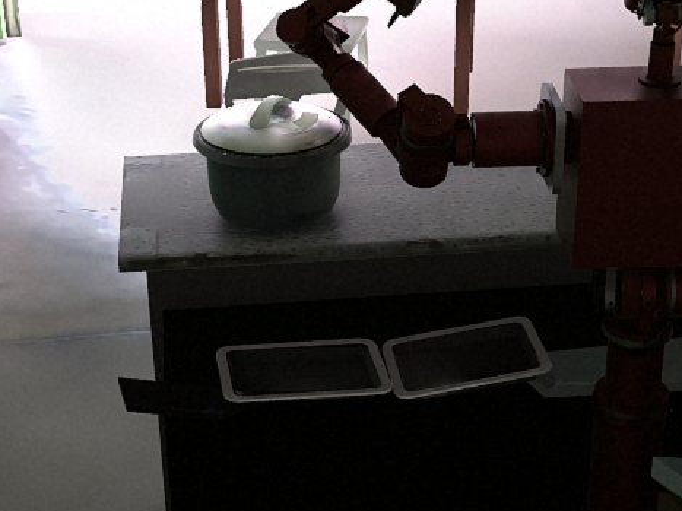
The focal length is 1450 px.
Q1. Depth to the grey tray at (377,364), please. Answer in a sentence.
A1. The estimated depth of the grey tray at (377,364) from the camera is 2.98 metres.

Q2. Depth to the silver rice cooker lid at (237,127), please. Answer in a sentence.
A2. The estimated depth of the silver rice cooker lid at (237,127) from the camera is 2.77 metres.

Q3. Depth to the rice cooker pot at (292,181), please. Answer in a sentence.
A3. The estimated depth of the rice cooker pot at (292,181) from the camera is 2.74 metres.

